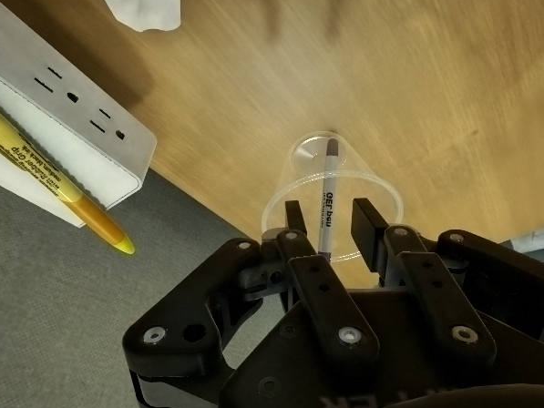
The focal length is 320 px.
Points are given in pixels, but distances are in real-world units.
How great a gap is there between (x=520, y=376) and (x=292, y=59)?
0.675 ft

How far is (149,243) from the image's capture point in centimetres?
36.1

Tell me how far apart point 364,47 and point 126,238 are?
20.2 cm

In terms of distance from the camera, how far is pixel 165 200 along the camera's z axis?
0.41 meters

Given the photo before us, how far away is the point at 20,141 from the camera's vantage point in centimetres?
15.4

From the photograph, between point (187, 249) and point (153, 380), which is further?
point (187, 249)

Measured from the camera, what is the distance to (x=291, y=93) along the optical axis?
23.8 cm

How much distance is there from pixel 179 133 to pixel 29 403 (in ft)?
0.73

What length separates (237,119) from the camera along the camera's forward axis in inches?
9.97

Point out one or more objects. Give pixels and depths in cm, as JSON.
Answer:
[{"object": "gel pen", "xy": [324, 220], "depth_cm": 25.5}, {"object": "yellow pen", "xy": [20, 149], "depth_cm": 15.5}]

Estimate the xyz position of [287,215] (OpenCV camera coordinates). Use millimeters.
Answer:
(7, 5, 150)

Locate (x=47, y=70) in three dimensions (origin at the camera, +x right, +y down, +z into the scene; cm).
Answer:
(-11.3, -6.7, 16.2)

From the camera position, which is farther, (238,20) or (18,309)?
(18,309)

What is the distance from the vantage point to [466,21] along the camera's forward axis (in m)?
0.21

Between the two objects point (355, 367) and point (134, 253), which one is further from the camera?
point (134, 253)

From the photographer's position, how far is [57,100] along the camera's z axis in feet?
0.52

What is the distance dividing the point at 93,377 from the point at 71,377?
0.68 inches

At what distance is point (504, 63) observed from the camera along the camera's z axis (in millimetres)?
226
